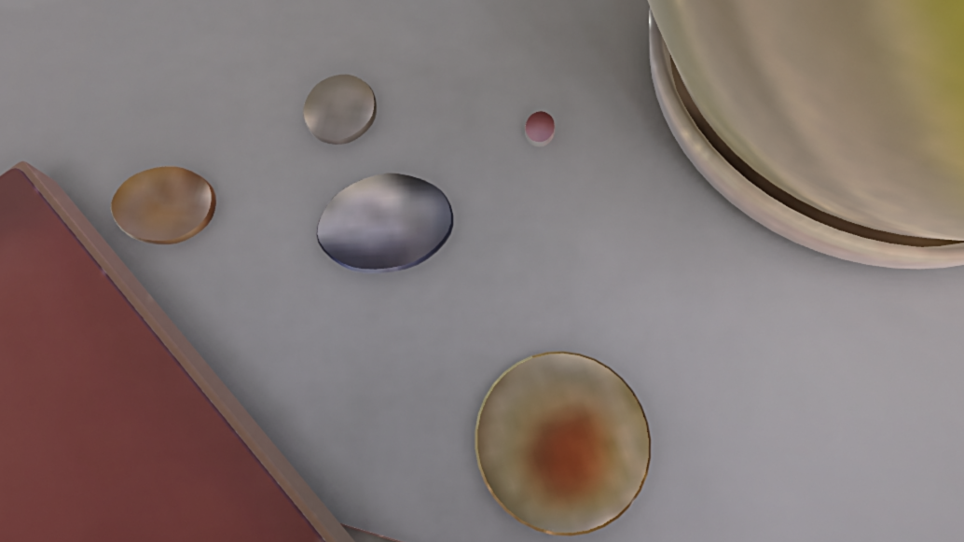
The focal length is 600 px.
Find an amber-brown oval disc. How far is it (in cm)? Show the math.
Position in the image: (175, 190)
Edge pixels: (110, 205), (216, 205)
Apparent size = 216 - 110 = 106 px
True size ~ 3.0 cm
Depth = focal length * true size / apparent size = 600 * 3.0 / 106 = 17.0 cm
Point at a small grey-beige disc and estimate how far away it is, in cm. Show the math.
Position in the image: (340, 98)
Edge pixels: (313, 136), (366, 83)
Apparent size = sqrt((366 - 313)**2 + (136 - 83)**2) = 75 px
True size ~ 2.3 cm
Depth = focal length * true size / apparent size = 600 * 2.3 / 75 = 18.4 cm
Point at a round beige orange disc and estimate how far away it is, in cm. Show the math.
Position in the image: (534, 443)
Edge pixels: (563, 350), (563, 535)
Apparent size = 535 - 350 = 185 px
True size ~ 4.7 cm
Depth = focal length * true size / apparent size = 600 * 4.7 / 185 = 15.2 cm
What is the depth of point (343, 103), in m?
0.18
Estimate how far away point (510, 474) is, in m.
0.15
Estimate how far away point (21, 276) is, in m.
0.15
